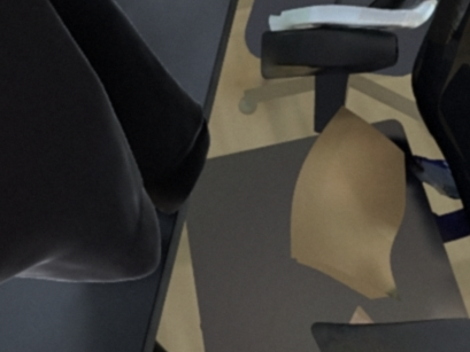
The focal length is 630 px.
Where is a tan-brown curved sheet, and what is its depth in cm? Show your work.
Position in the image: (362, 209)
Edge pixels: (330, 276), (399, 148)
Apparent span = sqrt((399 - 330)^2 + (276 - 148)^2) = 145 px
Actual span ≈ 25.2 cm
Depth = focal length * actual span / apparent span = 630 * 25.2 / 145 = 109.5 cm
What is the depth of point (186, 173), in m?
0.828
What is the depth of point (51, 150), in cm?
51.2
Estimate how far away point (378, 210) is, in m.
1.022
